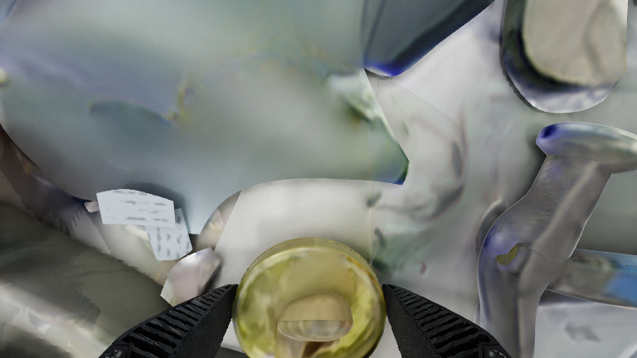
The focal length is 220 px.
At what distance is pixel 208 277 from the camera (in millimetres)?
133

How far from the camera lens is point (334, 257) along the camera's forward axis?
4.46 inches

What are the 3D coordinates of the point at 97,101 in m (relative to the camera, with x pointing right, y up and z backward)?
(-0.106, 0.037, -0.107)

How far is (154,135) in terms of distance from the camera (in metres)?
0.11

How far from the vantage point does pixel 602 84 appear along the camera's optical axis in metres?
0.12

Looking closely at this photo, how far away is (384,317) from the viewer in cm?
12.0

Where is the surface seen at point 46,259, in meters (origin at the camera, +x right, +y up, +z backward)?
(-0.152, -0.045, -0.125)

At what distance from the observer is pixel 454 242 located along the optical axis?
136mm

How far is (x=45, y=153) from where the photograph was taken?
0.11m

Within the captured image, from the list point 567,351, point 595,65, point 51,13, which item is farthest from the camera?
point 567,351

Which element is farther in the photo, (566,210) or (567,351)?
(567,351)

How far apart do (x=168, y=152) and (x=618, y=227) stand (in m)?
0.26

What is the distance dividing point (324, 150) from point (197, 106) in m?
0.07

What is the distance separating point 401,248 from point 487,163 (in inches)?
2.73

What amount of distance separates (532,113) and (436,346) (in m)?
0.13

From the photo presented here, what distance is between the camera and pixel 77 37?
95 mm

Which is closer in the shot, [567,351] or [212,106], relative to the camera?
[212,106]
